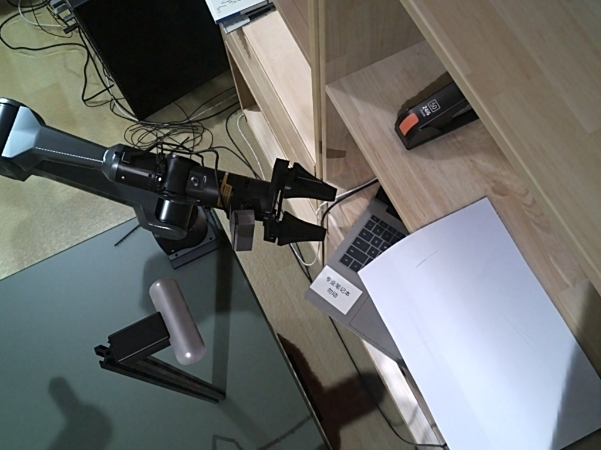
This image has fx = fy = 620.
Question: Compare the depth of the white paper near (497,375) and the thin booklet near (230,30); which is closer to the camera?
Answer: white paper

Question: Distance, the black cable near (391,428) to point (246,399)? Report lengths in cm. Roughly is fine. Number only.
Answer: 80

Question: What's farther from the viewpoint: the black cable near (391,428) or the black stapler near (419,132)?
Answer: black cable

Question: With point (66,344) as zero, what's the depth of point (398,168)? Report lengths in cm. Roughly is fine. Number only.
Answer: -30

